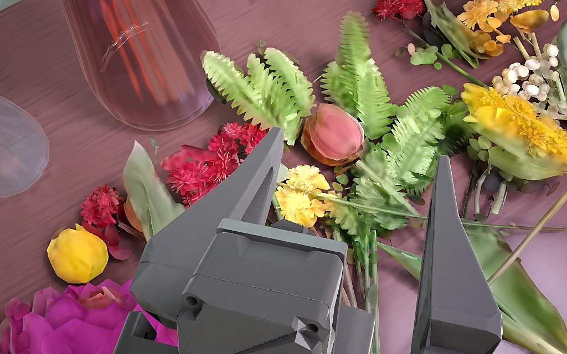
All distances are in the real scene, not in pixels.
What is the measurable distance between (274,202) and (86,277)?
142mm

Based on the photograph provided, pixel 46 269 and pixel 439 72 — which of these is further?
pixel 439 72

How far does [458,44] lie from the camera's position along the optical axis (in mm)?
522

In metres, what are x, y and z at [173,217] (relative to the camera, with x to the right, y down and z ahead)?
(-0.076, 0.028, 0.456)

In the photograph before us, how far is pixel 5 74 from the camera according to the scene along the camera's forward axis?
539mm

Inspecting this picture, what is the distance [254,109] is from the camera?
0.48m

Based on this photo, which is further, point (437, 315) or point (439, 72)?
point (439, 72)

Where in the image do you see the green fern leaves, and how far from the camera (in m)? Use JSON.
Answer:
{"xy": [408, 146], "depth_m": 0.483}

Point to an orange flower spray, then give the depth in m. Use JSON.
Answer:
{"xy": [473, 44], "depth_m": 0.515}

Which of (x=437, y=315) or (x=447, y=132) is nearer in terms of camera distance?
(x=437, y=315)

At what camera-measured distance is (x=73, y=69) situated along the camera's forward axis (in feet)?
1.77

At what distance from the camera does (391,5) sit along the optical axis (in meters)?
0.52

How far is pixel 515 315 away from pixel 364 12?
0.26m

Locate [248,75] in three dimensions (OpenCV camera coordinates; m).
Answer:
(-0.028, -0.081, 0.530)

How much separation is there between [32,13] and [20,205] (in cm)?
16.9

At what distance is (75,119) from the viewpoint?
1.718ft

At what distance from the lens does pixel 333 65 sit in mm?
517

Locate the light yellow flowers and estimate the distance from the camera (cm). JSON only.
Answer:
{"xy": [302, 202], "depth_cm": 46.0}

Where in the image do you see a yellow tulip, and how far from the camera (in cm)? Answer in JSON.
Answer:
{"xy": [84, 258], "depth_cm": 45.9}

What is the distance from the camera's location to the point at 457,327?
180 millimetres

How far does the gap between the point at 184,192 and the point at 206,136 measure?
0.09 meters
